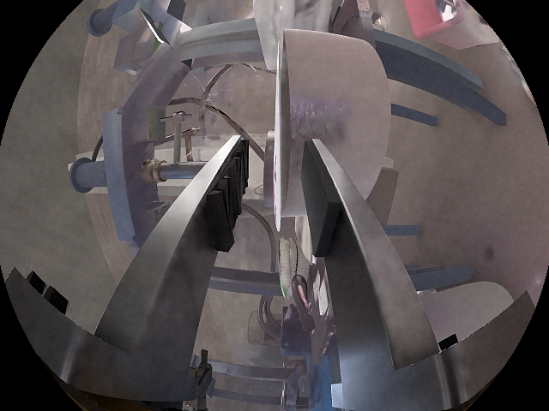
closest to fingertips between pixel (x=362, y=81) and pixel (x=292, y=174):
Pixel (x=292, y=174)
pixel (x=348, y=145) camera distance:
0.120 m
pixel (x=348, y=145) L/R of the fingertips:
Right
